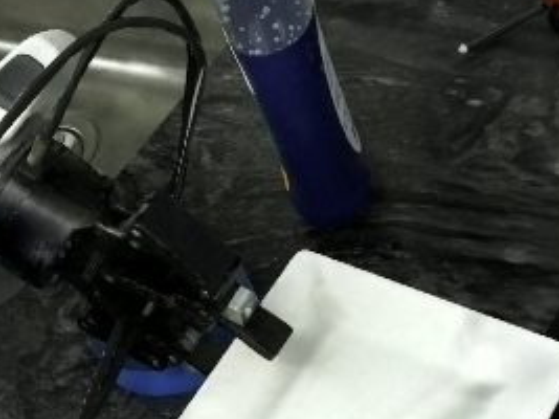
Input: Which is the more faraway one, the surface at (539, 250) or the surface at (32, 11)? Reply in plain English.
Output: The surface at (32, 11), I'd say.
Input: Distance of the surface at (32, 317) from the lens? Reply in plain English.
Output: Its depth is about 974 millimeters.
Input: Depth to the surface at (185, 135), please. Reply in plain English.
Output: About 794 millimeters.
Input: I need to know: is the surface at (379, 378) over 2000 millimeters from the camera?
Output: no
Input: Give me the range from the camera to the surface at (70, 153). Reply in plain English.
Output: I'd say 793 millimeters.
